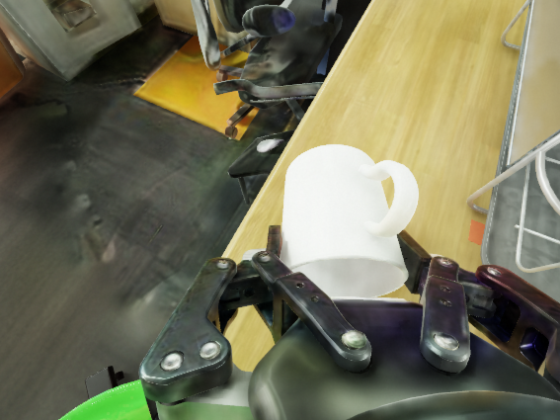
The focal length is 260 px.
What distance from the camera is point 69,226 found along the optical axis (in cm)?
104.9

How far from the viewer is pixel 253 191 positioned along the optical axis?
3.625 feet

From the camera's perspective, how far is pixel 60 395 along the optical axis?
817mm

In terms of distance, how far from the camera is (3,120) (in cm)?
128.2

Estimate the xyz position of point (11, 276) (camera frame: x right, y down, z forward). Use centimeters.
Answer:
(-99.4, 24.6, 97.2)

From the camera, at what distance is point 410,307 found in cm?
9.4

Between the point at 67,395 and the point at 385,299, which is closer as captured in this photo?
the point at 385,299

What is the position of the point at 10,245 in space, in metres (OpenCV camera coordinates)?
(-1.046, 0.139, 1.021)

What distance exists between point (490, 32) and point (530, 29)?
0.413 ft

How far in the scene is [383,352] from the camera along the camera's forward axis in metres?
0.077

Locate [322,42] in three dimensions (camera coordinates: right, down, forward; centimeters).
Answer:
(16.3, -63.7, 99.5)

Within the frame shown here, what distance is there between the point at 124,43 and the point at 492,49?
1.808 metres

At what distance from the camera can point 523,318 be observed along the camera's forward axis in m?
0.097

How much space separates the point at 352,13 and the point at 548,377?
1.289 meters

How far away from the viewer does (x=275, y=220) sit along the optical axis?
234mm

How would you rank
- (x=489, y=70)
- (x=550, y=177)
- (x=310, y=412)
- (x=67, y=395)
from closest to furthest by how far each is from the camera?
(x=310, y=412)
(x=550, y=177)
(x=489, y=70)
(x=67, y=395)

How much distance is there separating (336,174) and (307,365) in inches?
4.10

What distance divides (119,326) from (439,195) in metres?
1.045

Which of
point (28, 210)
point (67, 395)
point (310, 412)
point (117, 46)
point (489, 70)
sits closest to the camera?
point (310, 412)

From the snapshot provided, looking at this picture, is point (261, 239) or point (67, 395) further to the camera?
point (67, 395)

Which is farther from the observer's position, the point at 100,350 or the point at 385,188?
the point at 100,350

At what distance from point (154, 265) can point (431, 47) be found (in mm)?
1017

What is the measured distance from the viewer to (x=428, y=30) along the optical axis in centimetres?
34.1
